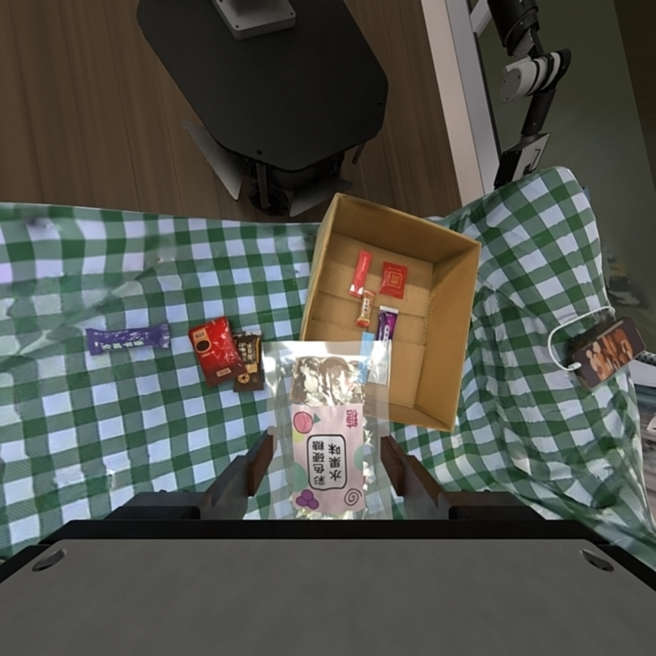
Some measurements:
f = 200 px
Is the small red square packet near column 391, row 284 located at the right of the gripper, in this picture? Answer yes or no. Yes
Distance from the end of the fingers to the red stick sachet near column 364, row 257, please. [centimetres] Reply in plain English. It measures 34.7 cm.
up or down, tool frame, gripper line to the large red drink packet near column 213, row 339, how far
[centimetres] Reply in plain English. Jog 7.5 cm up.
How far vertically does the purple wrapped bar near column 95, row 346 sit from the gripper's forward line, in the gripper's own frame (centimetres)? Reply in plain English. A correction of 6.3 cm up.
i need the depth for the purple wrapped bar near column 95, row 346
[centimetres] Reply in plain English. Maybe 30.7 cm.
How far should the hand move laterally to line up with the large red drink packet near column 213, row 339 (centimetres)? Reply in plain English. It comes to 19.5 cm left.
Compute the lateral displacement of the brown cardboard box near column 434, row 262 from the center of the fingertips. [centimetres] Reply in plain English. 23.4 cm right.
